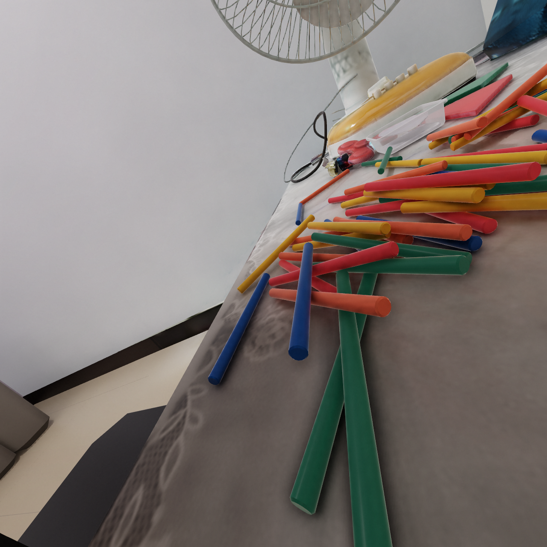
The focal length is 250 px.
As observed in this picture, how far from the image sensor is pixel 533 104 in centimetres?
12.0

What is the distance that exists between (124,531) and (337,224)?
130 millimetres

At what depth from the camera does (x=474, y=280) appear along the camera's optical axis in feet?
0.224

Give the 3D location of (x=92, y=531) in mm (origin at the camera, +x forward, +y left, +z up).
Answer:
(349, 255, -365)

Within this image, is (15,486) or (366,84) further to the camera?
(15,486)

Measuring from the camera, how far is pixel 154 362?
1.400 m

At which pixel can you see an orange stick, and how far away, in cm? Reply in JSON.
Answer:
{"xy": [343, 300], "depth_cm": 6.7}

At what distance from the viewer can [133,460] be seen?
1.397ft

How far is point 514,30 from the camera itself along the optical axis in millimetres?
354

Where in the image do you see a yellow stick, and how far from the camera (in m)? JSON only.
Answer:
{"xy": [372, 230], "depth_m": 0.097}

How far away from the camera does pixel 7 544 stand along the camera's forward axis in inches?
8.32

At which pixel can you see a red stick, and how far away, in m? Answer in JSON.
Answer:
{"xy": [514, 172], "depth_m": 0.070}

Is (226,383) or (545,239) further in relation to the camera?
(226,383)

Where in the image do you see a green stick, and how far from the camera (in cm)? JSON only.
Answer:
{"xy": [356, 417], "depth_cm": 4.5}

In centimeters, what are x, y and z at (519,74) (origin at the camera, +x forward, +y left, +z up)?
(23.8, -23.7, 19.1)

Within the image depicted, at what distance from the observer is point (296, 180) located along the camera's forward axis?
0.523 metres

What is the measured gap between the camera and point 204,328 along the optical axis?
4.479ft

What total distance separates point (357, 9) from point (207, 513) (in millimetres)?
573

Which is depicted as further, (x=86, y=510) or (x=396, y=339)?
(x=86, y=510)

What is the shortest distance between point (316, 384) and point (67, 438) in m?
1.726

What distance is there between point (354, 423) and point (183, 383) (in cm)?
8.6
